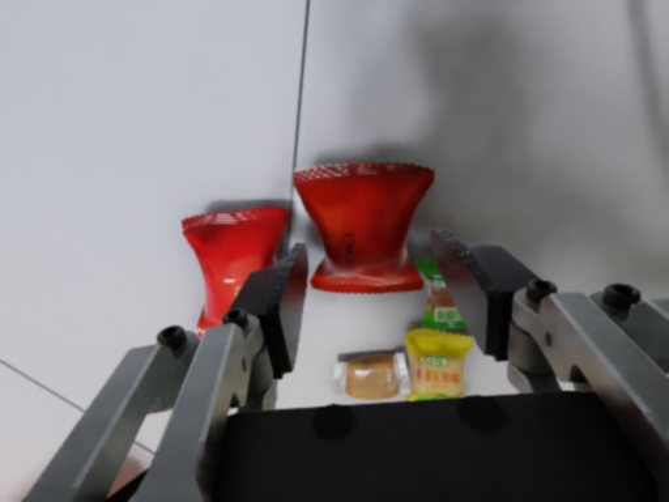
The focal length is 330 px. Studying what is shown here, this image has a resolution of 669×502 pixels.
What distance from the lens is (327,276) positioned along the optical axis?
14.1cm

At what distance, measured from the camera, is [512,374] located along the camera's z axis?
76mm

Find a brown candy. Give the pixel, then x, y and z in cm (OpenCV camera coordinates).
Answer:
(380,384), at (2.2, 6.5, 15.9)

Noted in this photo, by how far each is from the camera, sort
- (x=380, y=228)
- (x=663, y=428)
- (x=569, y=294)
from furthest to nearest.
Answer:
(x=380, y=228), (x=569, y=294), (x=663, y=428)

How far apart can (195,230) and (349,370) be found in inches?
3.78

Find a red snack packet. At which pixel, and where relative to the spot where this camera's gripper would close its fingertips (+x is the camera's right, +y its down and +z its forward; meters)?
(354, 262), offset (-0.006, 0.005, -0.018)

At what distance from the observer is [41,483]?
37 mm

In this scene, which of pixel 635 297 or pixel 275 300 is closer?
pixel 635 297

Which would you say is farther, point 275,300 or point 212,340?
point 275,300

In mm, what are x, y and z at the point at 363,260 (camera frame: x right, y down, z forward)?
(11, 4, 120)

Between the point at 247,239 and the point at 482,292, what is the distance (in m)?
0.09

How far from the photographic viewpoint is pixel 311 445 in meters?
0.04

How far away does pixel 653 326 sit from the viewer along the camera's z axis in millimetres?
52

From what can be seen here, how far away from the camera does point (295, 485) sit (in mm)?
39

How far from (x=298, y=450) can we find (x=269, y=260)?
99 mm

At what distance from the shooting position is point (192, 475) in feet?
0.12

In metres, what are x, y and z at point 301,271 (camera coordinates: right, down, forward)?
(-0.012, 0.007, 0.115)

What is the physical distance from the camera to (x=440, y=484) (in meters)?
0.04

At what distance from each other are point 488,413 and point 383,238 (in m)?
0.08
